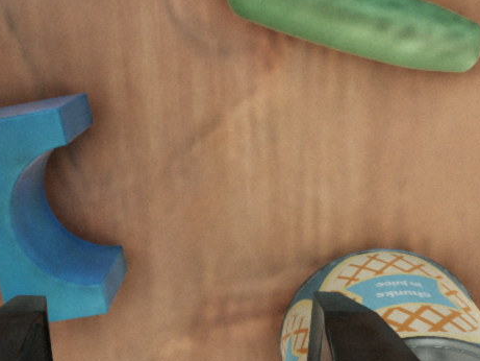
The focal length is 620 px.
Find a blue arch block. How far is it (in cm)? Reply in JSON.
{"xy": [19, 138], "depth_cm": 16.5}
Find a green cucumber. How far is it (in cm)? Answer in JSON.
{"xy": [422, 40], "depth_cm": 16.5}
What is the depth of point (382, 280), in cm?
17.7
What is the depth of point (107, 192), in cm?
19.8
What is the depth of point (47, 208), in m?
0.196
